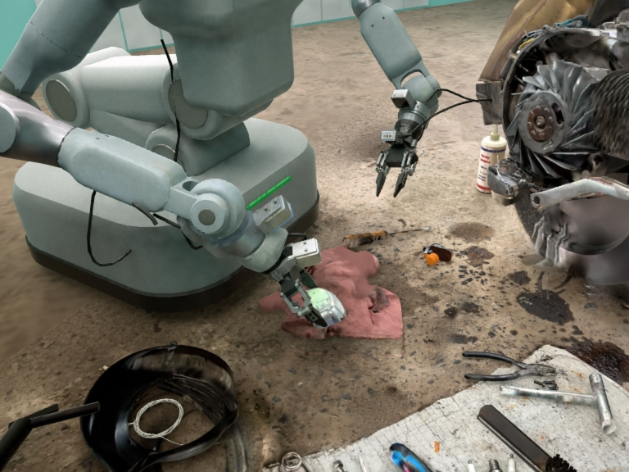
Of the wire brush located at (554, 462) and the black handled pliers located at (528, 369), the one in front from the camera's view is the wire brush.
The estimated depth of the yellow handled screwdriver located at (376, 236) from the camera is 140cm.
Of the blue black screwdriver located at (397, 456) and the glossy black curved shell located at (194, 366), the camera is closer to the blue black screwdriver.
